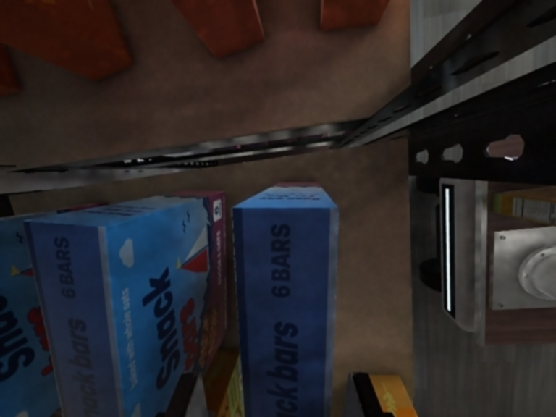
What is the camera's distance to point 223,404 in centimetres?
19.6

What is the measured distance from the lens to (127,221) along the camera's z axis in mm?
97

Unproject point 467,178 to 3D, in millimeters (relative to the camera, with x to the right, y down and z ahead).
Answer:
(110, -17, 123)

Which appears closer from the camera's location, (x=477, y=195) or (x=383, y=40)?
(x=383, y=40)

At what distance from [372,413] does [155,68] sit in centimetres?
28.3

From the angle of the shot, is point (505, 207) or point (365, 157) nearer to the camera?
point (365, 157)

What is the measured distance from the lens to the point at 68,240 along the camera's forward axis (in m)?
0.088

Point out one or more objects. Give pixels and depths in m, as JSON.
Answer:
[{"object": "blue box", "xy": [296, 286], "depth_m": 0.077}]

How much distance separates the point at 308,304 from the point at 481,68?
0.132 m

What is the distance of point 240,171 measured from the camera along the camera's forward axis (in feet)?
0.693

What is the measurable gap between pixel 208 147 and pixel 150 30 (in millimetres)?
115

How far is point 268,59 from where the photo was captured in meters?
0.186

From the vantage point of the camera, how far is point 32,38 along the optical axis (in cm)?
14.8

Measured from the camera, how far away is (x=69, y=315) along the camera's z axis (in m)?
0.095

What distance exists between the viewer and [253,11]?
149mm

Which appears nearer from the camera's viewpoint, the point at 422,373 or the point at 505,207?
the point at 505,207

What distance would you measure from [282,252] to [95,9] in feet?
0.831

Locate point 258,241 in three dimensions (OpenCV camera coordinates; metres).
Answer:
(-0.007, 0.012, 0.076)
